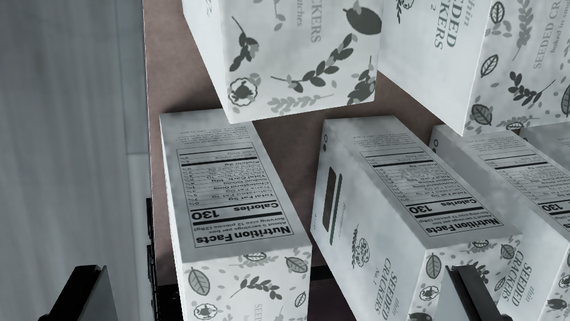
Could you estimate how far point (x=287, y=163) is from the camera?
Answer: 437 millimetres
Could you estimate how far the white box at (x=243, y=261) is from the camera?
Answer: 247 millimetres
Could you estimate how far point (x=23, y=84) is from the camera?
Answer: 426 millimetres
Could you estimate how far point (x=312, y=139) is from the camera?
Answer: 432 millimetres
